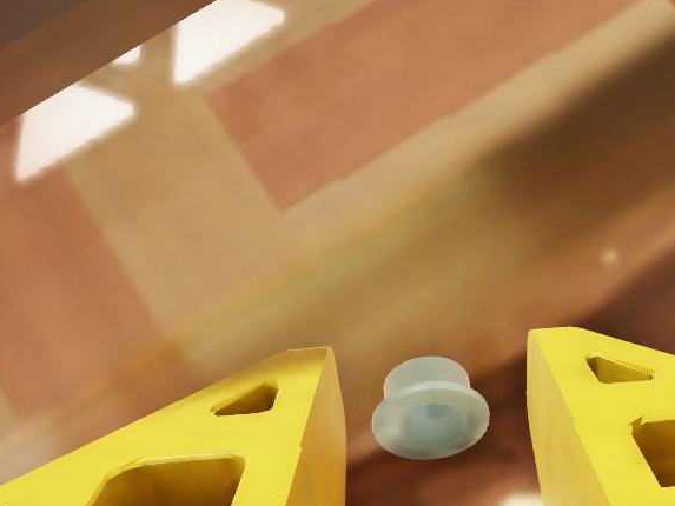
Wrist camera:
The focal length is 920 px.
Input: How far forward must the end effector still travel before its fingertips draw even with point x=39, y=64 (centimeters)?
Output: Something like 2.9 cm.
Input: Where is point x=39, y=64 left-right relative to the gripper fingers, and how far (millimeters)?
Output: 42 mm to the left.
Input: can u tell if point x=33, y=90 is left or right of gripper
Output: Left for point x=33, y=90.
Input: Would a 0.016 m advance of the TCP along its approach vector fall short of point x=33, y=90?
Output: Yes
